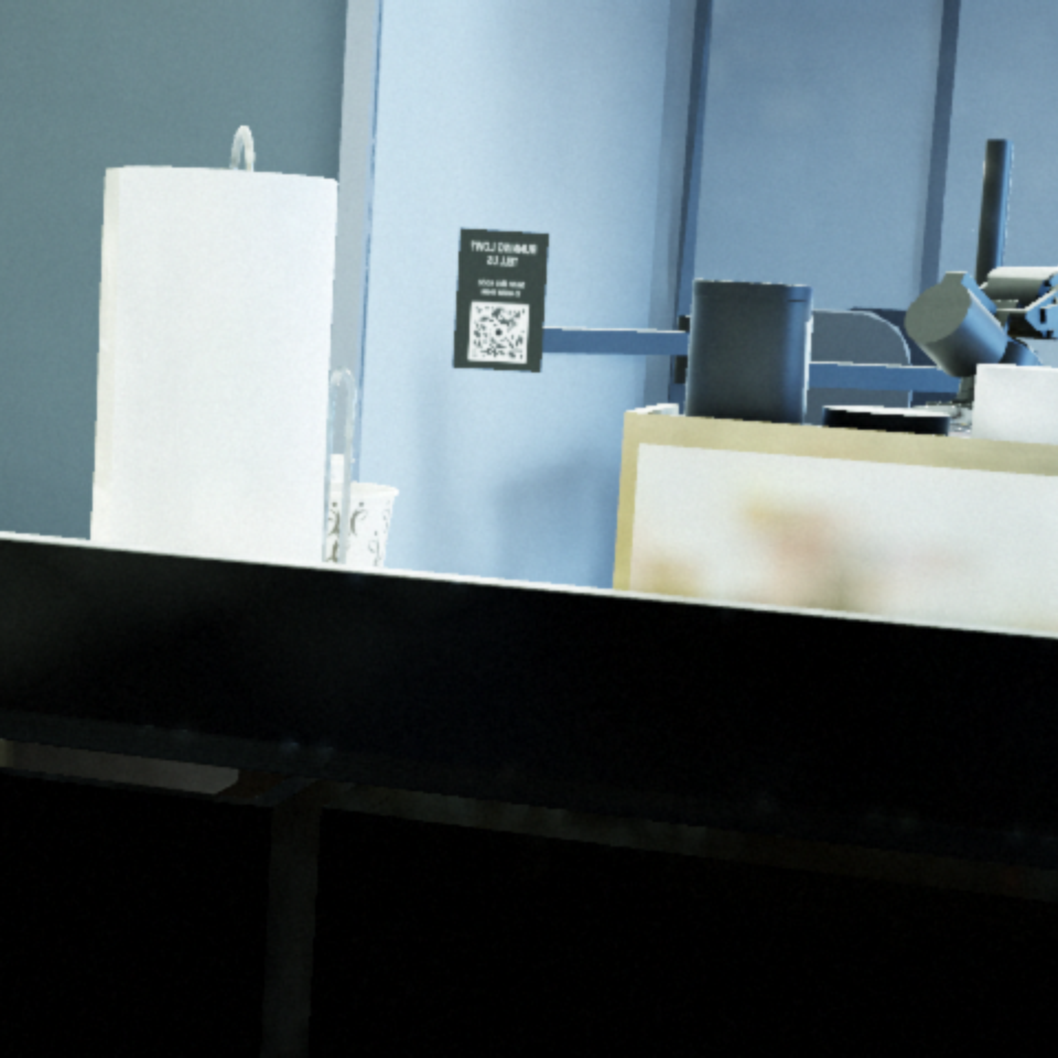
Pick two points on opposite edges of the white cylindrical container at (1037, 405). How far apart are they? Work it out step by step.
True size ~ 3.9 cm
Edges: (1035, 442), (1040, 368)
Size in pixels = sqrt((1040 - 1035)**2 + (442 - 368)**2) = 74 px
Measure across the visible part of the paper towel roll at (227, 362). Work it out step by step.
True size ~ 14.6 cm
Edges: (99, 357), (328, 367)
Size in pixels = sqrt((328 - 99)**2 + (367 - 357)**2) = 229 px
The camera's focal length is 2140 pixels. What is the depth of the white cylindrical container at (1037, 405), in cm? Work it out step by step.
Depth = focal length * true size / size in pixels = 2140 * 3.9 / 74 = 112.8 cm
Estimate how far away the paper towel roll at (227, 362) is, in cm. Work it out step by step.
Depth = focal length * true size / size in pixels = 2140 * 14.6 / 229 = 136.4 cm
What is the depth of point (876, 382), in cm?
243.4
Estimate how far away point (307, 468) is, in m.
1.320
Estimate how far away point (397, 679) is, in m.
1.208
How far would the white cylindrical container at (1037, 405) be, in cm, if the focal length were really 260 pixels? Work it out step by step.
Depth = focal length * true size / size in pixels = 260 * 3.9 / 74 = 13.7 cm
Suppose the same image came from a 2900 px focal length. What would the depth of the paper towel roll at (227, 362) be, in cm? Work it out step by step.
Depth = focal length * true size / size in pixels = 2900 * 14.6 / 229 = 184.9 cm
